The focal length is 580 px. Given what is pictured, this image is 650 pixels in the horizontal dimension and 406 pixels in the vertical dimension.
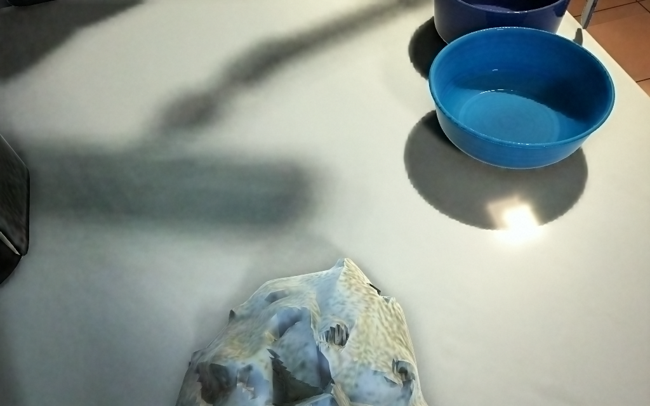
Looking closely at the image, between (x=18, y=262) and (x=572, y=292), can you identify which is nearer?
(x=572, y=292)

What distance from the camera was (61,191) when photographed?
401mm

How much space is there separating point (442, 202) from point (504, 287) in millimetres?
69

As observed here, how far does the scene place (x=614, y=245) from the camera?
1.141 ft

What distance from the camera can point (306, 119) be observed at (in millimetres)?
430

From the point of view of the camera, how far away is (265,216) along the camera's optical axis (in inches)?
14.85

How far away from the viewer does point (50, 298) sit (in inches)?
13.75

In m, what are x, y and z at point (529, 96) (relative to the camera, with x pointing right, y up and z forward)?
(0.150, 0.078, 0.423)

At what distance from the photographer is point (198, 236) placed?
370 millimetres

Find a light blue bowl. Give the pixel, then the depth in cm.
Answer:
(521, 92), 42.7 cm

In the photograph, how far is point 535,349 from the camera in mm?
311

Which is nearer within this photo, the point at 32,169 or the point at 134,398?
the point at 134,398

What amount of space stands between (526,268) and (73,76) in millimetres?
382

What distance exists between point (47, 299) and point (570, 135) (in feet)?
1.160

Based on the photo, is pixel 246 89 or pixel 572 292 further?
pixel 246 89

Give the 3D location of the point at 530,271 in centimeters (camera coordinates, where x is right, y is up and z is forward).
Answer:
(12.1, -4.1, 34.1)

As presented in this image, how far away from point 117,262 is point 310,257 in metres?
0.121

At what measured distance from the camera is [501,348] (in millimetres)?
313
